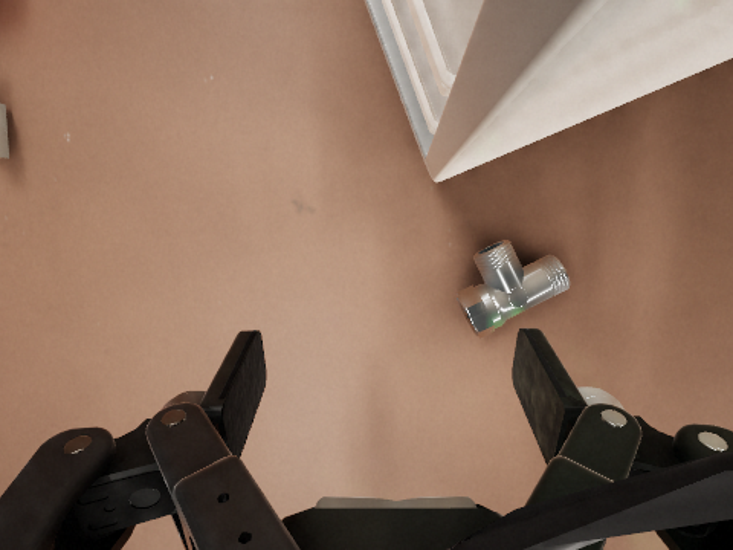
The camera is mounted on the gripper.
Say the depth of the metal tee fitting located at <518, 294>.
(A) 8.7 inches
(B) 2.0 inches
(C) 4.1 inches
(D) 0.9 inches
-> (A) 8.7 inches
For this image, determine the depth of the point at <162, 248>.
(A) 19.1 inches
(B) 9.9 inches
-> (B) 9.9 inches
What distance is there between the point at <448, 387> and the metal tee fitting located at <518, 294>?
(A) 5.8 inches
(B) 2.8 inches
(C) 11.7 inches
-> (B) 2.8 inches
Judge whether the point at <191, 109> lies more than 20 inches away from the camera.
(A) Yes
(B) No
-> (B) No
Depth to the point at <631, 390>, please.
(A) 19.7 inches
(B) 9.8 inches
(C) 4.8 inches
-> (B) 9.8 inches
